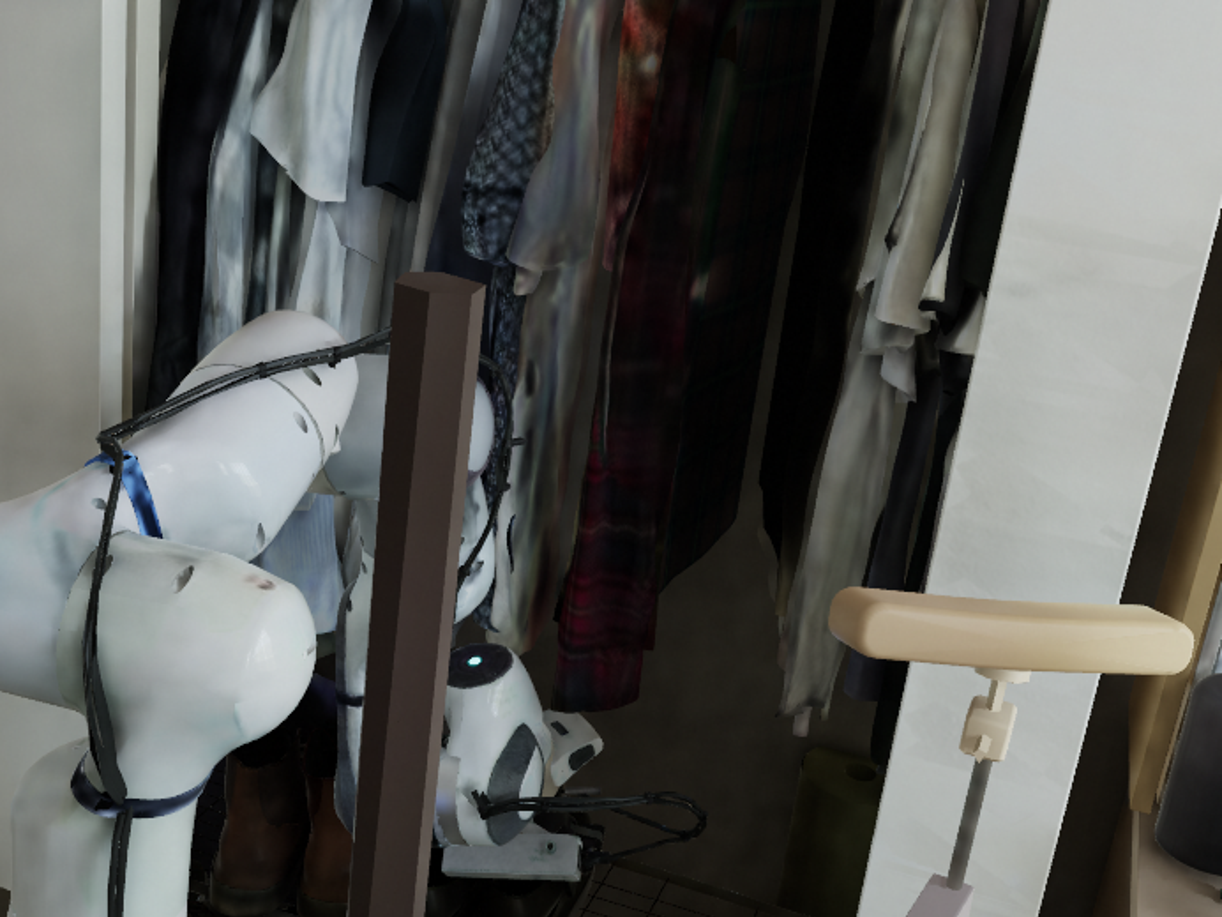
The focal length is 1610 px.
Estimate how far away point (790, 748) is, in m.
2.026
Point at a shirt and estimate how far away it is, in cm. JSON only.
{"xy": [818, 583], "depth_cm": 144.6}
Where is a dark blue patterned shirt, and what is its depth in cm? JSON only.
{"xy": [516, 90], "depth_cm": 134.6}
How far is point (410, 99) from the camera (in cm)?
140.8
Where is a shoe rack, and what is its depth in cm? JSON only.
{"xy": [670, 879], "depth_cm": 184.5}
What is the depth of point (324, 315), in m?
1.458
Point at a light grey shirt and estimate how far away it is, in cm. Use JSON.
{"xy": [357, 265], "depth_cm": 147.8}
